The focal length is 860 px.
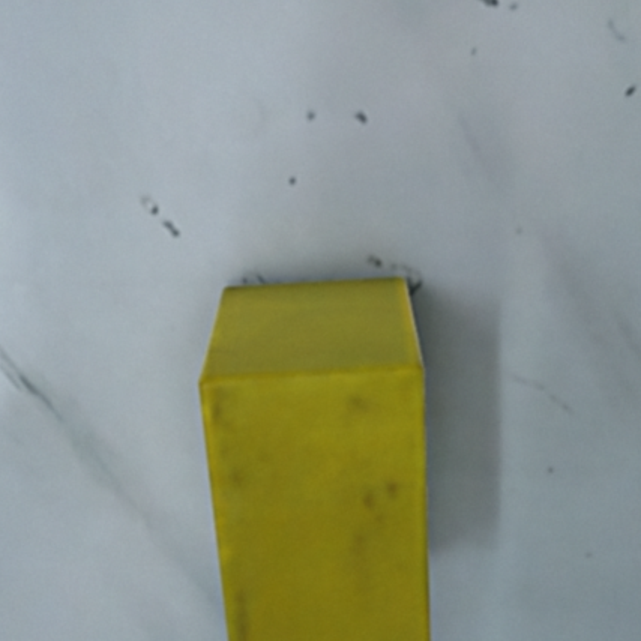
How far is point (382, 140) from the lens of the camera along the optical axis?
0.426 feet

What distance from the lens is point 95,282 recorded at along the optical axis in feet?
0.464

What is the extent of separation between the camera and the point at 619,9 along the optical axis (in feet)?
0.393

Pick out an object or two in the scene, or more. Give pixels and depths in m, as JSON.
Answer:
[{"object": "yellow box", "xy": [323, 538], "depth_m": 0.127}]

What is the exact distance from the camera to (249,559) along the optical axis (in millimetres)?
128

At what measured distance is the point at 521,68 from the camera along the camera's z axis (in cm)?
12.4

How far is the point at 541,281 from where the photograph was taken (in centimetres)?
14.1

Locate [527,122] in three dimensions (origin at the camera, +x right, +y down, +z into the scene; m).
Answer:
(0.032, -0.031, 0.128)

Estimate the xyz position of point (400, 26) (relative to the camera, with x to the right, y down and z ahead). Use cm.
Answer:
(1.2, -4.4, 12.1)

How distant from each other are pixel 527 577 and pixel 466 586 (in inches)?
0.45

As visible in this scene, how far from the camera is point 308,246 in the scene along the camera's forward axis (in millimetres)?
138

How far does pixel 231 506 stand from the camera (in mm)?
124
